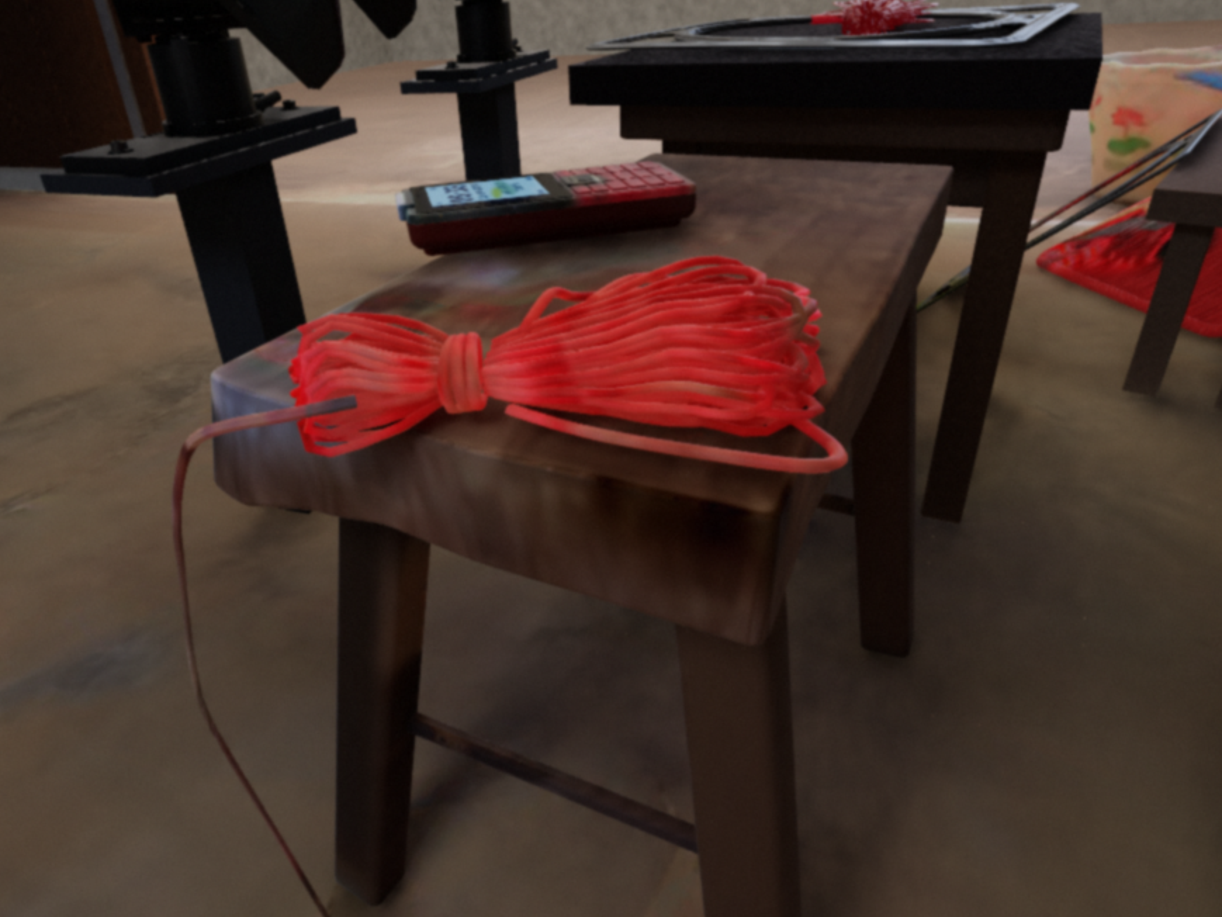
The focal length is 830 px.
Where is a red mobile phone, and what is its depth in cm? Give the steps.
Location: (536, 213)
Edge pixels: (406, 223), (695, 190)
Size in the image = √((695 - 406)² + (223 - 190)²) = 291 px
Real size ≈ 11.9 cm
Distance = focal length × real size / size in the image = 830 × 11.9 / 291 = 33.9 cm
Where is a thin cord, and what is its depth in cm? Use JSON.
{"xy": [176, 507], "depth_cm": 20.2}
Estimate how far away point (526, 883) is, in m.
0.424
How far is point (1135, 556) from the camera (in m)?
0.612
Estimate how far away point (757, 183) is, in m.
0.415
